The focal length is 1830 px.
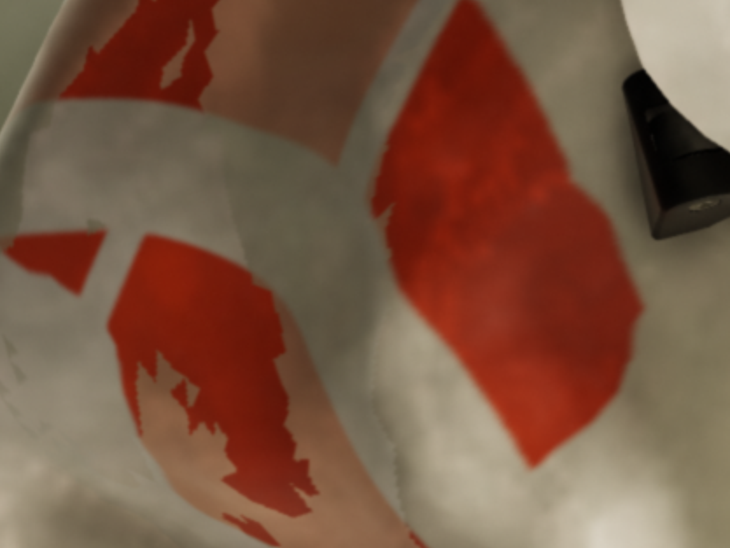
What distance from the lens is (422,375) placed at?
13.70 inches

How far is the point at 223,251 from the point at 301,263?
0.022 metres

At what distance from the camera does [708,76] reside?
301mm

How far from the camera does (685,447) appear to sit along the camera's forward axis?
35.1cm

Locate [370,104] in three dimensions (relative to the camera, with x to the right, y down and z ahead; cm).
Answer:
(0.1, -3.3, 35.4)

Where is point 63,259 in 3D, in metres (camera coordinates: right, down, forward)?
(-0.066, -0.003, 0.404)

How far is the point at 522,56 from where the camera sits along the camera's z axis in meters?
0.341

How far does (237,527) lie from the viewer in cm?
40.9

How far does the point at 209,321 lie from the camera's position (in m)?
0.383

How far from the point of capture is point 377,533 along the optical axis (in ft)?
1.193

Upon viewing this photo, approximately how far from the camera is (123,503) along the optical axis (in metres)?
0.438

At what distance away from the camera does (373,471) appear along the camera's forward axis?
353 mm

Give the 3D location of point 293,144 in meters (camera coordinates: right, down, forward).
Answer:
(-0.014, -0.026, 0.370)
